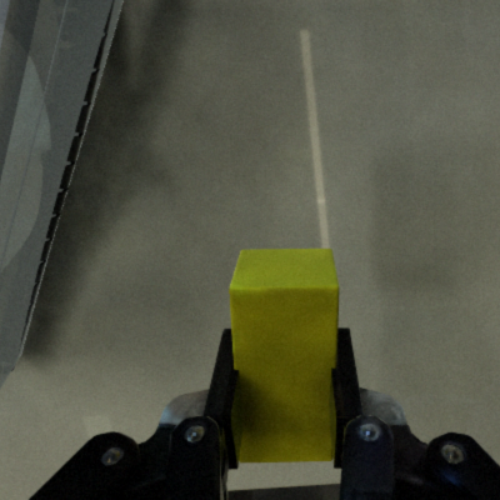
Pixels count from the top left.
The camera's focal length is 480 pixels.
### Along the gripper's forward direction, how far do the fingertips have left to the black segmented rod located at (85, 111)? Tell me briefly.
About 65 mm along the axis.

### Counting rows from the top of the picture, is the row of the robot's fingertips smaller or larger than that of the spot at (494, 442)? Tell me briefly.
The row number is smaller for the robot's fingertips.

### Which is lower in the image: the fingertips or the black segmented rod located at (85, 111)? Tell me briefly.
The fingertips are lower in the image.

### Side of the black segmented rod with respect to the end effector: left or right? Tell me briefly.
From what I can see, left.

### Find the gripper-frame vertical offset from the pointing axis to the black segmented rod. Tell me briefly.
Moving 63 mm up aligns it.

